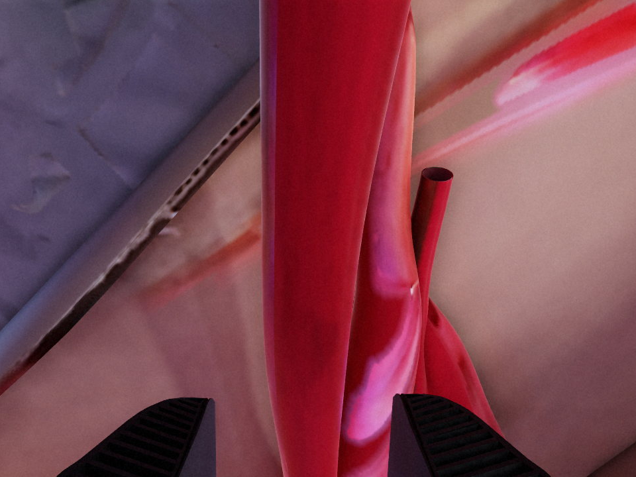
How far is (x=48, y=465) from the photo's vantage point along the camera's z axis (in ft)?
0.709

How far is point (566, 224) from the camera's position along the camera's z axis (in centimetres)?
20.6

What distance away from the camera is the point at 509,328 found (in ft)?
0.735

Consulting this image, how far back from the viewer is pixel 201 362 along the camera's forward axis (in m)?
0.206

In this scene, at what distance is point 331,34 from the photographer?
0.100 metres

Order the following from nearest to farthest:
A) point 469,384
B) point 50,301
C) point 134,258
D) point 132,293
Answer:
point 134,258
point 50,301
point 132,293
point 469,384

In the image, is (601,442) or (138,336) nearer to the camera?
(138,336)

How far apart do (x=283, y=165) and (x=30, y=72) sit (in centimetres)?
8.1

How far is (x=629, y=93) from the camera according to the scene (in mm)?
186

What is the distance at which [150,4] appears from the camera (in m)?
0.154

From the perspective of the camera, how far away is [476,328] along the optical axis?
221 millimetres

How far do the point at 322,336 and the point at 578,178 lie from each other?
105mm

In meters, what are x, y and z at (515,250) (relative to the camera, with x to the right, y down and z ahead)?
(0.066, 0.004, 0.207)

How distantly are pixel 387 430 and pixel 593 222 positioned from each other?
9.8 centimetres

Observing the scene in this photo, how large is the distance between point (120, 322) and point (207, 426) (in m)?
0.068

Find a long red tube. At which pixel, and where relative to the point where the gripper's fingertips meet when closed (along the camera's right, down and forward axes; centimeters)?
(319, 150), offset (0.4, -6.3, -3.9)

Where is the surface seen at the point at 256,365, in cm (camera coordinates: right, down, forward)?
(-2.1, 4.4, 21.1)

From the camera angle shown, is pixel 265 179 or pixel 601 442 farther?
pixel 601 442
